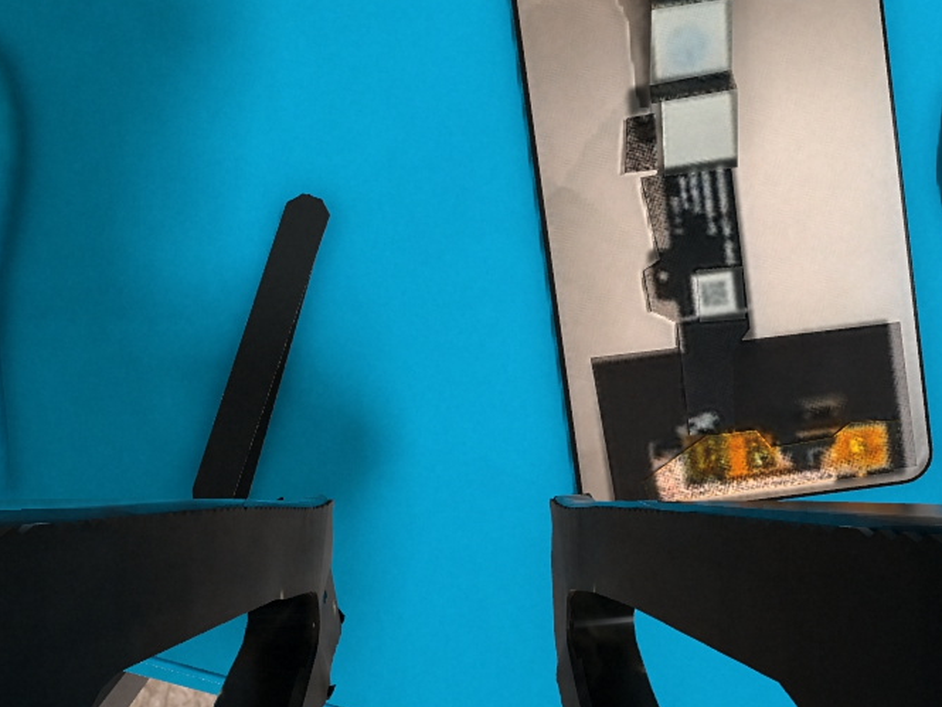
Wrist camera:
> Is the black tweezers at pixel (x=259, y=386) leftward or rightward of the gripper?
left
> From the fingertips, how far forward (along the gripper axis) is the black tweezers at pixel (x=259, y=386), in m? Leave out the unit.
0.062
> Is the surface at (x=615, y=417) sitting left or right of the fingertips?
right
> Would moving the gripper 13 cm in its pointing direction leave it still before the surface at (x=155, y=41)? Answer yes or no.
no
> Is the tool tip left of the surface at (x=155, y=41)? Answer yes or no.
no
